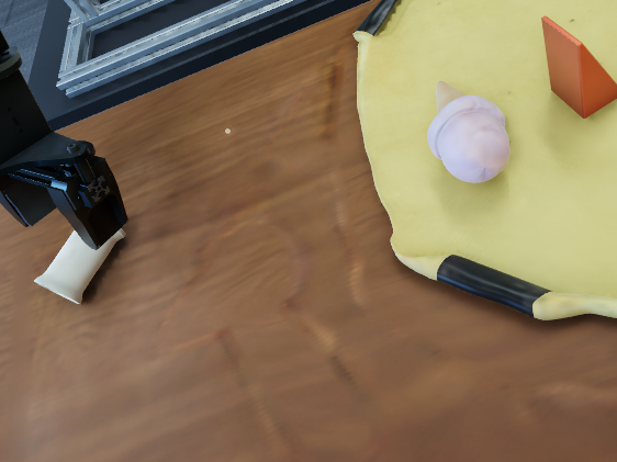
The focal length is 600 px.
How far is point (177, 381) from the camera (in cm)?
31.6
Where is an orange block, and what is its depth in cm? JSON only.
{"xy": [592, 91], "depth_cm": 30.8}
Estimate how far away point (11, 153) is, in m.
0.298
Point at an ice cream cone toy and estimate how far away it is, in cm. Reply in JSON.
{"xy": [456, 130], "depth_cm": 29.8}
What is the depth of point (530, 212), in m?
0.303
